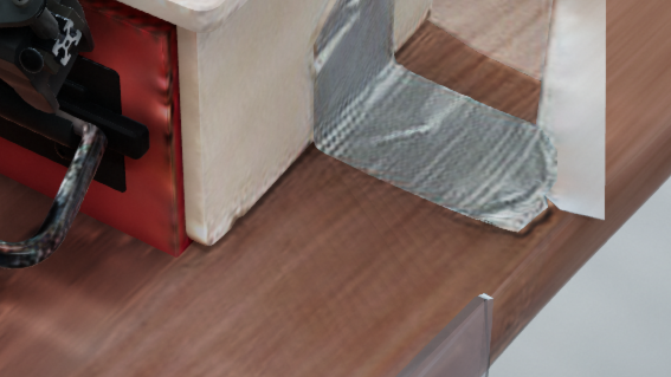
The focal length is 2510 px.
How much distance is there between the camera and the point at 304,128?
0.799 meters

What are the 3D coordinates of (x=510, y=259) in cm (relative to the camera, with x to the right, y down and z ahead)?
(5.4, 2.2, 77.4)

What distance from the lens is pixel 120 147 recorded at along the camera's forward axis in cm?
74.2

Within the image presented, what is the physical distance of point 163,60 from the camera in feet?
2.358

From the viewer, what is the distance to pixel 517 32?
0.852m

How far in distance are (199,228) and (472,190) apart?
0.298 ft

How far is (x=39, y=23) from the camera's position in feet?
2.208

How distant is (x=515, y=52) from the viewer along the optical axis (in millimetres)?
845

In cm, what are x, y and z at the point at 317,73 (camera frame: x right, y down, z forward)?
(-0.6, -3.6, 78.8)

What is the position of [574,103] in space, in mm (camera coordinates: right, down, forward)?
(78, -28, 826)

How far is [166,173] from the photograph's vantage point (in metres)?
0.750

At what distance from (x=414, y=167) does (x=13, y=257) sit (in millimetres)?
150

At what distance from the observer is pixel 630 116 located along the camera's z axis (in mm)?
823

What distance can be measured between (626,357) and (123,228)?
947 millimetres

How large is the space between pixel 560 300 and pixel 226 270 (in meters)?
0.972

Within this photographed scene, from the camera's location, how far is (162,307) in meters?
0.757
